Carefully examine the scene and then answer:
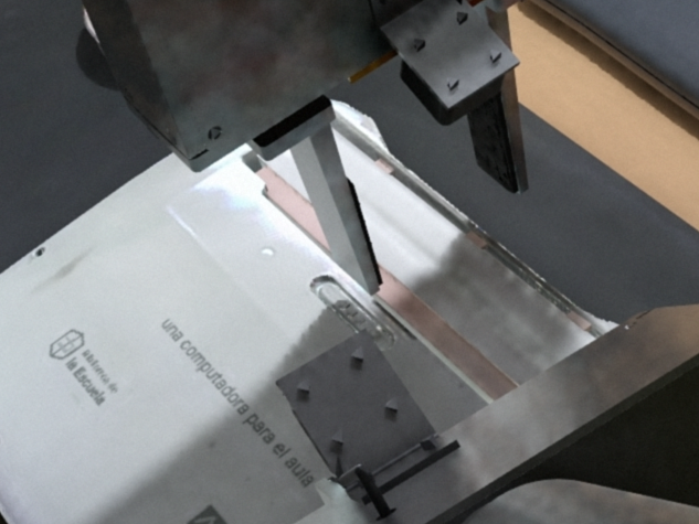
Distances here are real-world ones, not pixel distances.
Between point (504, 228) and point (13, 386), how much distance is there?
0.199 metres

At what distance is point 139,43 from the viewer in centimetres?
42.5

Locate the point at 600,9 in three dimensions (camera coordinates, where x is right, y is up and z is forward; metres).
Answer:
(0.107, 0.108, 0.667)

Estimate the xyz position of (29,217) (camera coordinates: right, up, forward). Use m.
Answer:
(-0.140, 0.019, 0.683)

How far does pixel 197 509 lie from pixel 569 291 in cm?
16.5

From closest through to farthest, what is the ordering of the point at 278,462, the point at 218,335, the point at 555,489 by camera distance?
the point at 555,489, the point at 278,462, the point at 218,335

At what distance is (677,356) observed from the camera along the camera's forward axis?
0.339 metres

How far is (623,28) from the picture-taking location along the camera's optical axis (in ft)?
2.153

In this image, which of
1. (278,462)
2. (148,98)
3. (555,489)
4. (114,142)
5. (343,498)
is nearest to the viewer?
(555,489)

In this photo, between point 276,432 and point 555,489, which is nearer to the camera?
point 555,489

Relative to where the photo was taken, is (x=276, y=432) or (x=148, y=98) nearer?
(x=148, y=98)

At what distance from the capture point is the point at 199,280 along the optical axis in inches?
23.43

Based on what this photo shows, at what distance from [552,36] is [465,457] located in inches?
14.59

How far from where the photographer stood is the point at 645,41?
64.7cm

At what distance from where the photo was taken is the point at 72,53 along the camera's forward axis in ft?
2.481

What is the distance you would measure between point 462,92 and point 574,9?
23.5 centimetres

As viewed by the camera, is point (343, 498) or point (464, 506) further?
point (343, 498)

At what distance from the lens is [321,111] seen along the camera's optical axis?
0.479 meters

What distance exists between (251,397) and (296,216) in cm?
8.9

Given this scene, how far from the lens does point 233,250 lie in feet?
1.973

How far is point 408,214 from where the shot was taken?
596 millimetres

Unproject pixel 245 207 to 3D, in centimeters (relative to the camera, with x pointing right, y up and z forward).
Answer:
(-4.1, 2.1, 61.6)

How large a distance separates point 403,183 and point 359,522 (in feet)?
0.921
